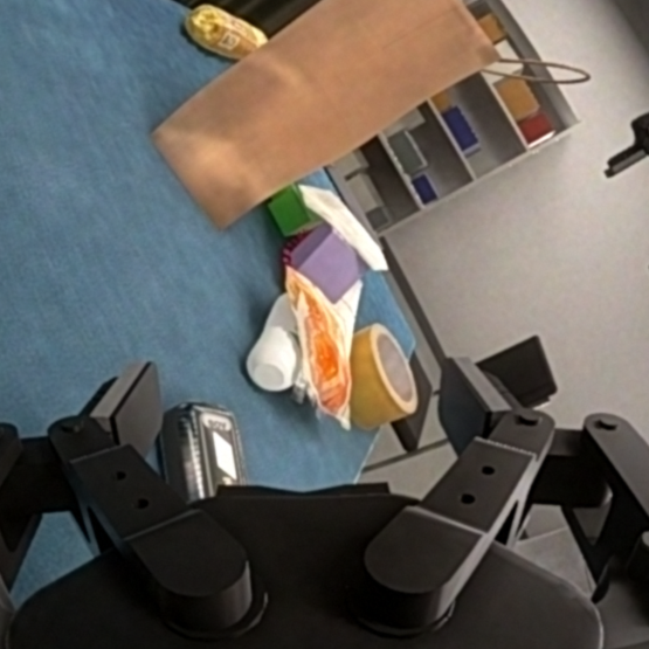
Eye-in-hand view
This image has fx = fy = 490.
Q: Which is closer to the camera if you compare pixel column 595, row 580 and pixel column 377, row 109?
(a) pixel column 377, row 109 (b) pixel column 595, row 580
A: b
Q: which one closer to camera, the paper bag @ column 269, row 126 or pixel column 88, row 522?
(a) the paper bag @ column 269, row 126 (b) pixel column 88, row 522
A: b
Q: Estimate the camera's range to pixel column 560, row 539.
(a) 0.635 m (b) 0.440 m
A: b
